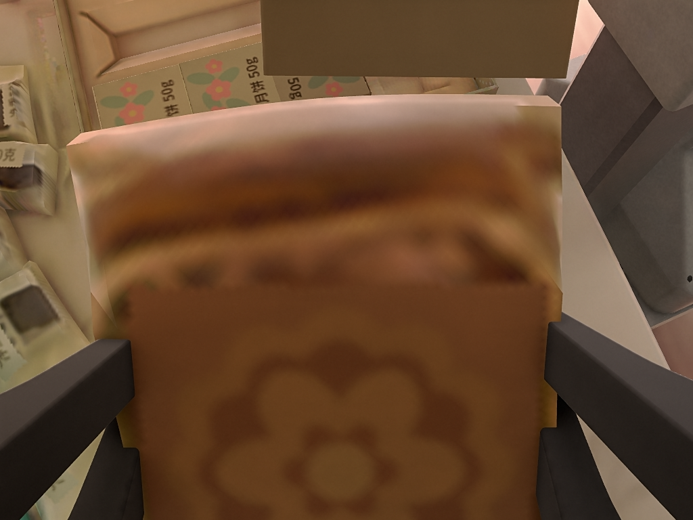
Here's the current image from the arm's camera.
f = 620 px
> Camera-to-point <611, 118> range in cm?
Approx. 75.2cm
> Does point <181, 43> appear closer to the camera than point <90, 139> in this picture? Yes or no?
No
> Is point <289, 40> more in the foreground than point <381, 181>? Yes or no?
No
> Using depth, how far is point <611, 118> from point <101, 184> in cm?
Approx. 75.9cm
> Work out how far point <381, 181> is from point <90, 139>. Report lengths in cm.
Approx. 5.3cm
